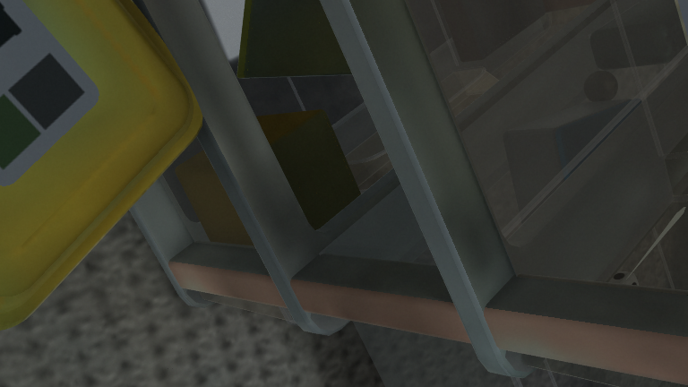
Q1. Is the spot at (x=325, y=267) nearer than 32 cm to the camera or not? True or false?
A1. True.

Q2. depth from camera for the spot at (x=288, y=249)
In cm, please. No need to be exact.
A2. 21 cm.

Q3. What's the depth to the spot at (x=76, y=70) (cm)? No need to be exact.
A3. 17 cm.

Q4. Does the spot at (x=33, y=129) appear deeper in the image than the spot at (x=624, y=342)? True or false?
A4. True.

